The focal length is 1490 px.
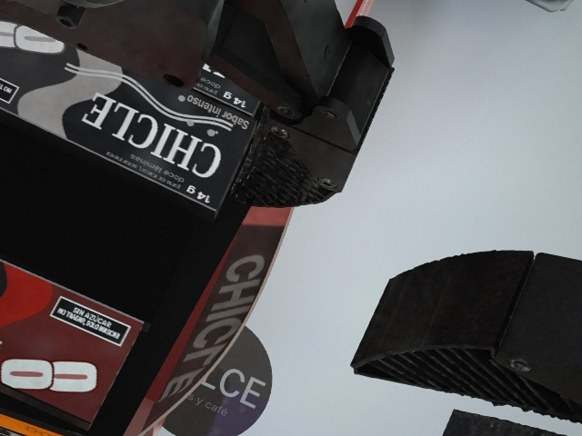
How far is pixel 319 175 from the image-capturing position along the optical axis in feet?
1.270

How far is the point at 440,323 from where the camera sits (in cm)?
33.1

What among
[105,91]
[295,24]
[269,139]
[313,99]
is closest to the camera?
[295,24]

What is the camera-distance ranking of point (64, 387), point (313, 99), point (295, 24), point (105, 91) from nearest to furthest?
1. point (295, 24)
2. point (313, 99)
3. point (64, 387)
4. point (105, 91)

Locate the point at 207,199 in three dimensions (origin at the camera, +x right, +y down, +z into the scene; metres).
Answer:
(-0.025, -0.006, 0.455)

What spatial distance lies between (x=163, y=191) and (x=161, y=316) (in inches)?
1.53

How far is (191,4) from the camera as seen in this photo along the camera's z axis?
11.65 inches

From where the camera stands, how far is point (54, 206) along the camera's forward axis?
44.6cm

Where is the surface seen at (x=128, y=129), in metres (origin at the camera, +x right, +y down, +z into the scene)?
(-0.050, -0.027, 0.458)

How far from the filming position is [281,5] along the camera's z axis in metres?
0.318

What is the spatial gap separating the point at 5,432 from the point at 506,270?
154 millimetres

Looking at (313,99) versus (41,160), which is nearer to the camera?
(313,99)

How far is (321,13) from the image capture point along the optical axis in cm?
34.0

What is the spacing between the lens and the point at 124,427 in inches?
17.85

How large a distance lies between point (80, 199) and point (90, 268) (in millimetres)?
22

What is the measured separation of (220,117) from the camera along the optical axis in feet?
1.520

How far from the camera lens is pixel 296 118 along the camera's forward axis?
0.358 m

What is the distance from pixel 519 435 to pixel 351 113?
10.9 centimetres

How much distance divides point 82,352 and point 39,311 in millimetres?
18

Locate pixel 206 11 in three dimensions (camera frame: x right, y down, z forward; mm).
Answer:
(-17, -41, 299)

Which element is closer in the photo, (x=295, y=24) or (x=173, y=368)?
(x=295, y=24)

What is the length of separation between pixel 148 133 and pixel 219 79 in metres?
0.029

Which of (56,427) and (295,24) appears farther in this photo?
(56,427)
